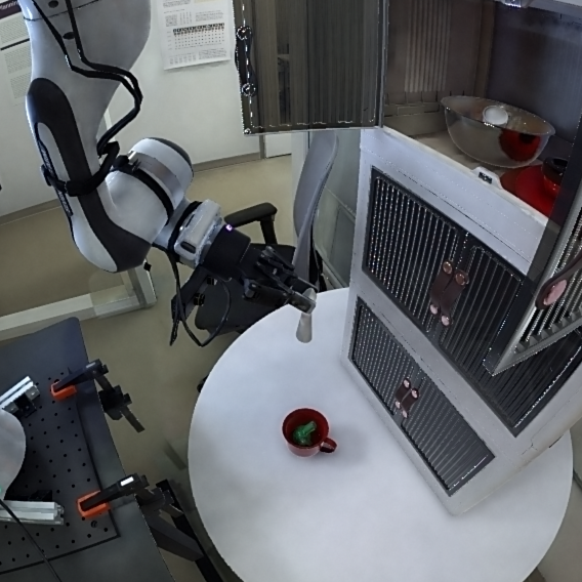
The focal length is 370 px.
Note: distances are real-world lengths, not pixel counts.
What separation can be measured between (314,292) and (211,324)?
2.878 feet

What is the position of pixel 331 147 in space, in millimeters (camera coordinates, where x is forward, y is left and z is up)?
(1123, -133, 460)

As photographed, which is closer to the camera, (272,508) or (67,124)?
(67,124)

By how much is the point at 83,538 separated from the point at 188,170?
1.608ft

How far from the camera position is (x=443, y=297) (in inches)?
17.96

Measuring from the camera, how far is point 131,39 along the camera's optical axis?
0.23 metres

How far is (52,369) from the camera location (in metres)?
0.55

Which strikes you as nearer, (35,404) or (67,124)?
(67,124)

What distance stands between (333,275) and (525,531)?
1393 millimetres

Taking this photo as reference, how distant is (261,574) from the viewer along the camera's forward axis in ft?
1.76

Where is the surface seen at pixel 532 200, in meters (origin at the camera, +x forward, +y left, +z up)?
(0.373, -0.293, 0.104)

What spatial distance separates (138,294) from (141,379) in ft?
2.02

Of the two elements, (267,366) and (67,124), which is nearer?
(67,124)

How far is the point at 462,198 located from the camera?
384 mm

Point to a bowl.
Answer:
(476, 139)

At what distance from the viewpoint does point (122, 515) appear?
1.260 feet

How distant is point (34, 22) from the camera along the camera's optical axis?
0.18 m

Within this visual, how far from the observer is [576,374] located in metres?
0.30
